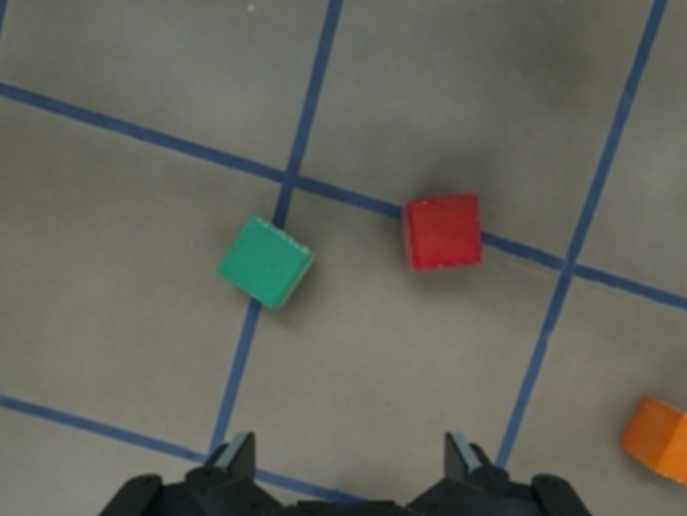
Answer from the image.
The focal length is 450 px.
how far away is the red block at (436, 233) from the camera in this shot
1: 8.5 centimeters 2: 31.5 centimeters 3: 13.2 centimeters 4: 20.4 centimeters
2

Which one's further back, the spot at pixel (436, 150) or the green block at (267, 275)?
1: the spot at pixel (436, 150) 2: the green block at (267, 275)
1

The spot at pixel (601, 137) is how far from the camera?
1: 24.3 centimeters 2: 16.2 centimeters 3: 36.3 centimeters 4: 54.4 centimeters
3

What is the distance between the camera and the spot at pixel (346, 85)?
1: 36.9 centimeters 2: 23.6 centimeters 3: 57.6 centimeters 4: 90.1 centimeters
1

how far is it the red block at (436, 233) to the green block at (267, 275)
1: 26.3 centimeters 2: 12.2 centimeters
2

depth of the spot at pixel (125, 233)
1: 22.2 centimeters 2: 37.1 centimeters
2

